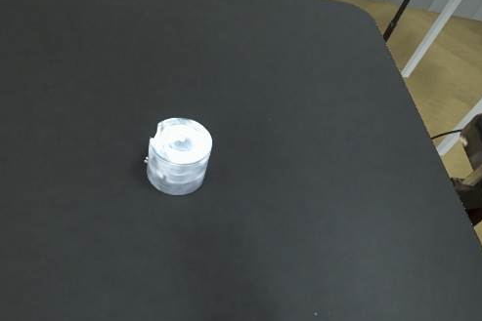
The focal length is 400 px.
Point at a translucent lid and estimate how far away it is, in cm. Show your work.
Pixel: (176, 139)
Endpoints: (167, 193), (186, 118)
Span in the image = √((186 - 167)² + (193 - 118)²) = 77 px
Physical span ≈ 7.6 cm
Distance = focal length × physical span / span in the image = 400 × 7.6 / 77 = 39.5 cm
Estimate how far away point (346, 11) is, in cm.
71.5
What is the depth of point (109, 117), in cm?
43.9
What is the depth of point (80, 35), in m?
0.514
